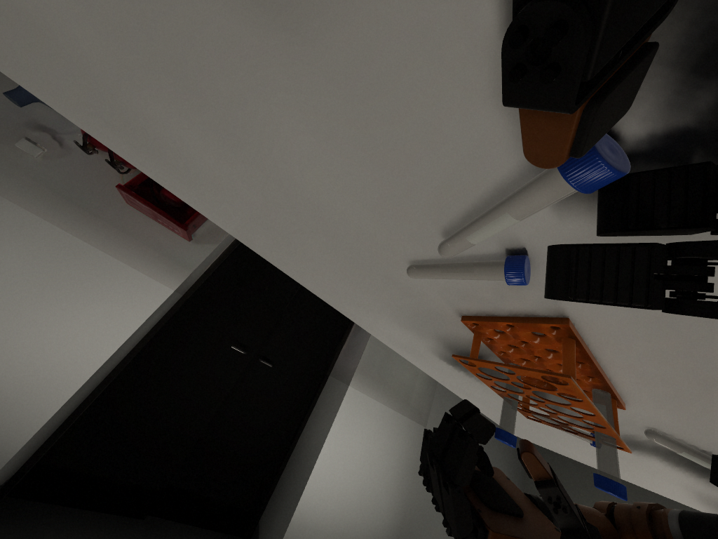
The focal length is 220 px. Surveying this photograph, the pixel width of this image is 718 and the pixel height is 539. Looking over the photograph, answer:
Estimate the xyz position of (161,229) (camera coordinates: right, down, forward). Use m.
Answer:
(-1.275, -0.261, 1.391)

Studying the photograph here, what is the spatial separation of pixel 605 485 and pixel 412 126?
1.210ft

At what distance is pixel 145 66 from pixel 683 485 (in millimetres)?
1031

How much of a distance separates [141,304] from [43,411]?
22.69 inches

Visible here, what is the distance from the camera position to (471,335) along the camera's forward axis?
299 mm

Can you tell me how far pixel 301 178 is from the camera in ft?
0.64

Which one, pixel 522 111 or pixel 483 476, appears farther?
pixel 483 476

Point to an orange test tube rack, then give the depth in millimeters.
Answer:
(545,369), 275 millimeters

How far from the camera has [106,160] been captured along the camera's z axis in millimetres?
1159

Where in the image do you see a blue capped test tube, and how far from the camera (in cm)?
(545, 194), 9.7 cm

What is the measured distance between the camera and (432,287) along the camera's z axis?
24.5 cm

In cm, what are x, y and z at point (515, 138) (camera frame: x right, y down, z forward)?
(7.6, -6.4, 10.5)

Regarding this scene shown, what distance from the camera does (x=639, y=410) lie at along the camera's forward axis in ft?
0.87

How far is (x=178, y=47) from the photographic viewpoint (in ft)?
0.47

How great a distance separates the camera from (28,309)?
1061 mm

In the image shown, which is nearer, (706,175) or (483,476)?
(706,175)

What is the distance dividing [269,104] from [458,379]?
62.0cm

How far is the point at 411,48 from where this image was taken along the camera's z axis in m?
0.10

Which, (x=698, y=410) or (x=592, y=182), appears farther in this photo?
(x=698, y=410)
